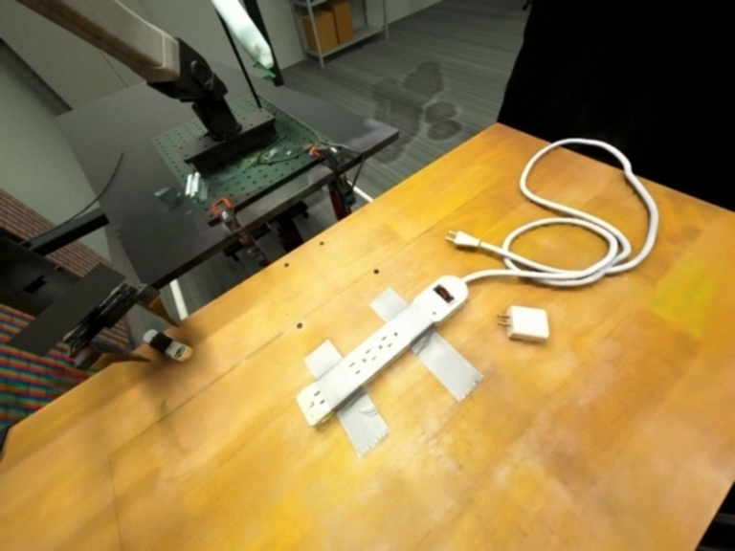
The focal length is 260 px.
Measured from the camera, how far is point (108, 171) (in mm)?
630

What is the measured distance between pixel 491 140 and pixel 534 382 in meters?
0.555

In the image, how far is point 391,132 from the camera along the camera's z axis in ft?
1.836

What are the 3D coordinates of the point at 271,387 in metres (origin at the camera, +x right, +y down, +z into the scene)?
(-0.139, 0.162, 0.369)

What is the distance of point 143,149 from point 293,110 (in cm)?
40.5

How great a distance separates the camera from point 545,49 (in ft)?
1.719

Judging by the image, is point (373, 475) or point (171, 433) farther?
point (171, 433)

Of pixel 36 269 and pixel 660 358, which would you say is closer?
pixel 36 269

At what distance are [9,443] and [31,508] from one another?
0.118 meters

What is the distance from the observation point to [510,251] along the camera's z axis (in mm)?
443

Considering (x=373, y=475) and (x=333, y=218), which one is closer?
(x=373, y=475)

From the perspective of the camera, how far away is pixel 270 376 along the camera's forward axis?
0.378 m

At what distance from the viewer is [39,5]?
269 millimetres

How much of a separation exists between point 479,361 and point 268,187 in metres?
0.469

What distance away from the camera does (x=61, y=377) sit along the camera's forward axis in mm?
769

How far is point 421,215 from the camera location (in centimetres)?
51.5

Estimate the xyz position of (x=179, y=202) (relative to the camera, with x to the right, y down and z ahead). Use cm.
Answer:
(-38.3, -14.9, 52.2)
